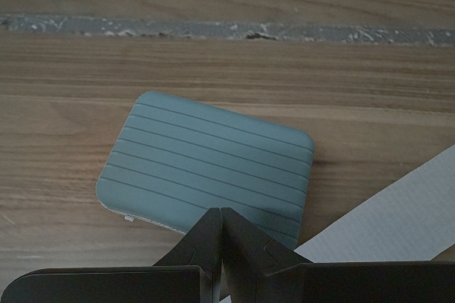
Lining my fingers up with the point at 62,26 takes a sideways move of 0.130 m to the left.
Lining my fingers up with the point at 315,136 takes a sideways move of 0.079 m to the right.
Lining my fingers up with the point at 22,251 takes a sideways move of 0.125 m to the left.
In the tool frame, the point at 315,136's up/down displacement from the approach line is 0.012 m up.
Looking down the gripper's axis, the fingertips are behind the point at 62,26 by 0.173 m.
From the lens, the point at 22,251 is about 0.184 m away.
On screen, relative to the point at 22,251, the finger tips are higher.
